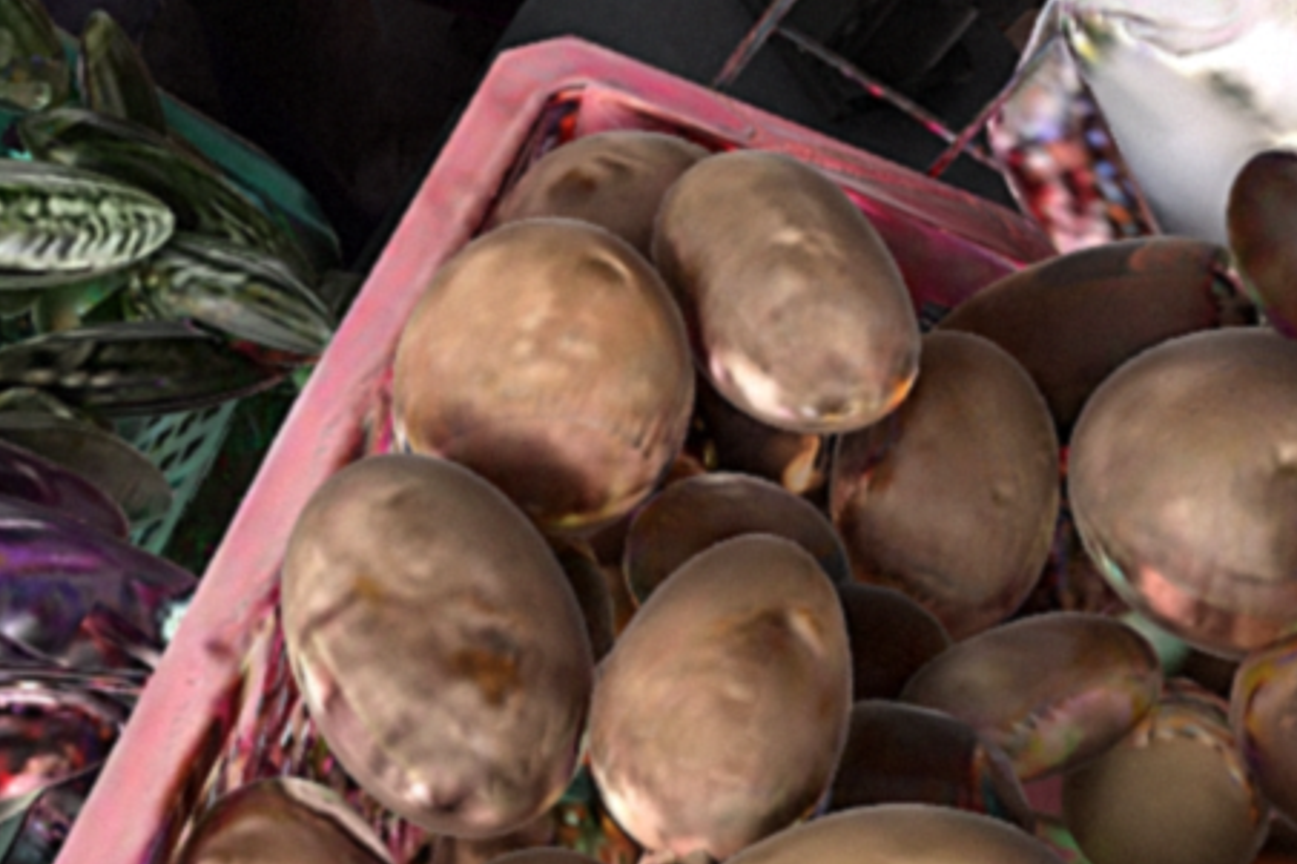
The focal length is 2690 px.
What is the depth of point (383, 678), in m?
0.498
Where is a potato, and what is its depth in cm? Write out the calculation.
Pixel: (710, 759)
Endpoints: (720, 543), (720, 858)
Size in pixels = 858 − 543 = 315 px
True size ≈ 6.2 cm
Depth = focal length × true size / size in pixels = 2690 × 6.2 / 315 = 52.9 cm
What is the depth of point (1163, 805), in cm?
52.7
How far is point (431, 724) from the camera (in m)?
0.497
